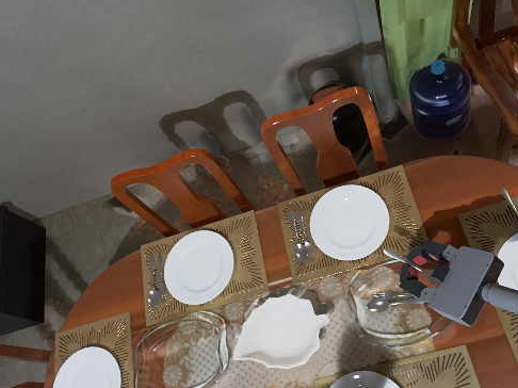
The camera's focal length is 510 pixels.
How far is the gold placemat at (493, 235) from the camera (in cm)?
156.3
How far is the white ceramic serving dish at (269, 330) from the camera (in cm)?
162.2
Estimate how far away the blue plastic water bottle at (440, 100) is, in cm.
231.6
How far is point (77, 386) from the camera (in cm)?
171.6
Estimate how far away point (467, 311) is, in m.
1.160
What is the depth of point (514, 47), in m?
2.232
